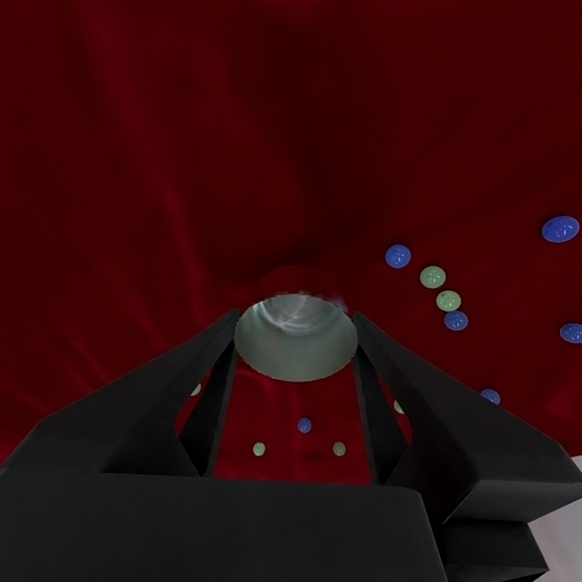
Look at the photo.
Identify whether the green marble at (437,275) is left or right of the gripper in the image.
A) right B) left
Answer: A) right
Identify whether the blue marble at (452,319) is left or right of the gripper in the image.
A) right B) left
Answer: A) right
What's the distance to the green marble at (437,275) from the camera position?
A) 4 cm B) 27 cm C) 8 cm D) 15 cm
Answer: D) 15 cm
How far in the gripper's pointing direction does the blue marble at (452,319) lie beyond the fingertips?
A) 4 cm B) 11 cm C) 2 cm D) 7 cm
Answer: A) 4 cm
